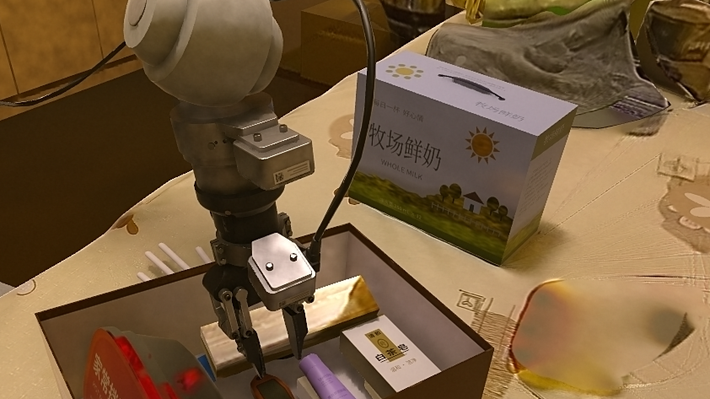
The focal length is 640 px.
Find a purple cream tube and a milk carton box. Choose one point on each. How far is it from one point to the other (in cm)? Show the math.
Purple cream tube: pixel (342, 397), depth ≈ 62.5 cm
Milk carton box: pixel (445, 173), depth ≈ 87.7 cm
Offset across the image ≈ 29.3 cm
Depth offset = 87.7 - 62.5 = 25.2 cm
Total distance = √(offset across the image² + depth offset²) = √(29.3² + 25.2²) = 38.6 cm
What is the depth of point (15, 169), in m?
2.080
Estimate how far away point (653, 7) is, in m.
1.431
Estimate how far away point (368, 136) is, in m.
0.928
